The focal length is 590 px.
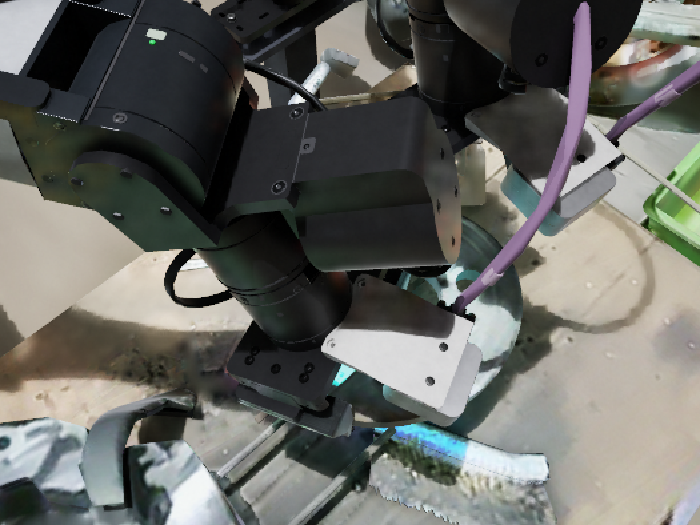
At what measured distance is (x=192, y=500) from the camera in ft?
1.221

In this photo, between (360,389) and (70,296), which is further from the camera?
(70,296)

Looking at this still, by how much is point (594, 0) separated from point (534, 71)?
0.103ft

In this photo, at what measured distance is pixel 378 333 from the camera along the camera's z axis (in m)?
0.310

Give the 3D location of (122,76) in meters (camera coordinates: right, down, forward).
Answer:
(-0.076, -0.062, 0.192)

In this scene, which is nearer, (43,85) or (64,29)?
(43,85)

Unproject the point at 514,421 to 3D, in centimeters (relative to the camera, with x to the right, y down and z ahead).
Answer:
(13.7, 13.3, 50.0)

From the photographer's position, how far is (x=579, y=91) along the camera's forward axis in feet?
0.741

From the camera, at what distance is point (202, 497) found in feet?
1.224

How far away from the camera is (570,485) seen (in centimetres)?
47.6

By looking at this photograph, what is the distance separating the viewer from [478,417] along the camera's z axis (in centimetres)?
50.2

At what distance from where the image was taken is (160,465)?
0.382m

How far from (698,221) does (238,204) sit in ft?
2.825

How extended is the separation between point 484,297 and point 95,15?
320 millimetres

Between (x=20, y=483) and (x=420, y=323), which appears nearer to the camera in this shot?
(x=420, y=323)

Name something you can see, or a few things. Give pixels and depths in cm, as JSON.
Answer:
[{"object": "wire brush", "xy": [527, 508], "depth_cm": 46.1}, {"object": "curved band", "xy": [99, 475], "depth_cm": 36.4}]

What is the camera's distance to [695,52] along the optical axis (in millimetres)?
858

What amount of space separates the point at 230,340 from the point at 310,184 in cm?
34.6
